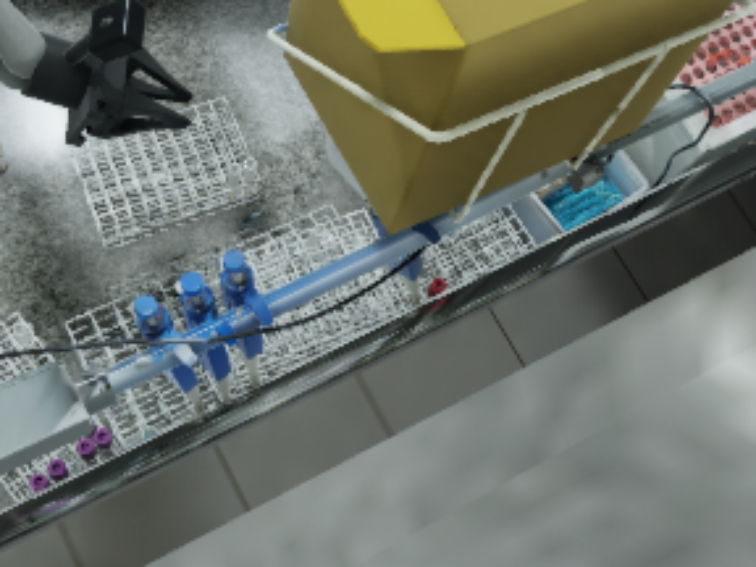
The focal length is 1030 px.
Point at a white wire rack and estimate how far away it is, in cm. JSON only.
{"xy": [98, 182], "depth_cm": 110.6}
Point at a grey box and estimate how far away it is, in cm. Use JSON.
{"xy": [53, 413], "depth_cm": 71.2}
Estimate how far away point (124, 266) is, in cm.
108.4
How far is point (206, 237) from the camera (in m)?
1.10
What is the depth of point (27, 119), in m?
1.13
